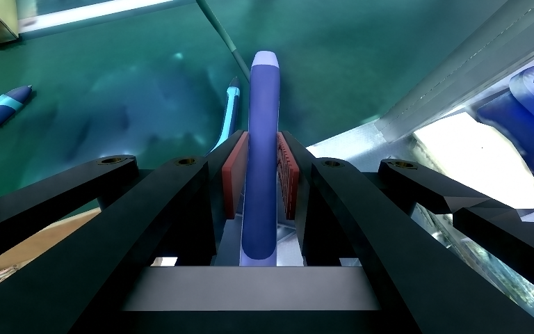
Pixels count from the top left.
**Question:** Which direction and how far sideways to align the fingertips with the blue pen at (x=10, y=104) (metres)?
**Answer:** 0.37 metres left.

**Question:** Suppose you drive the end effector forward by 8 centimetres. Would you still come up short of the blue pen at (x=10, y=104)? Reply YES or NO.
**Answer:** YES.

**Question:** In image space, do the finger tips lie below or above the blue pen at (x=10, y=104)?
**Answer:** Below.

